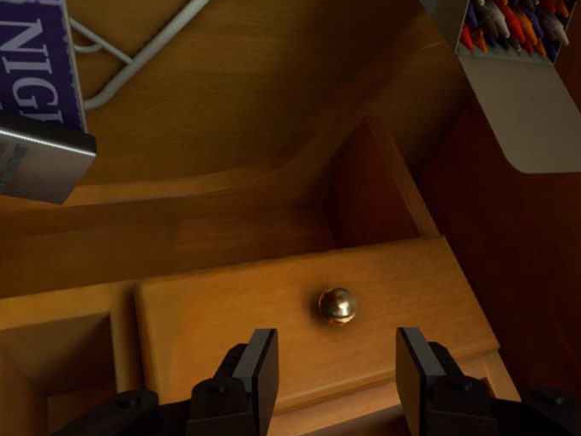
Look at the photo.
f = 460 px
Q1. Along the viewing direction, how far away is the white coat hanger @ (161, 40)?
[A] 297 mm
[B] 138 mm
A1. A

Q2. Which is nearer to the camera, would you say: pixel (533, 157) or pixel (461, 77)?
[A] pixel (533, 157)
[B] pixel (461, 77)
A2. A

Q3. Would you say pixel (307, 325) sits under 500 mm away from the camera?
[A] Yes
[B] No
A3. A

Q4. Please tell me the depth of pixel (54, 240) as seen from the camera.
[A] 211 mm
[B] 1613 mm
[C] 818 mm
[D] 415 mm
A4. D

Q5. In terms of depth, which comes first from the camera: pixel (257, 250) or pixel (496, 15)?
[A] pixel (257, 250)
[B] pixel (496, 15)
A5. B

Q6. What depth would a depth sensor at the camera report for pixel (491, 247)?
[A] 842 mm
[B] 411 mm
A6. B

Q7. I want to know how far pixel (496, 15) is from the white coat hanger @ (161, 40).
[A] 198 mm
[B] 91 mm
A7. A

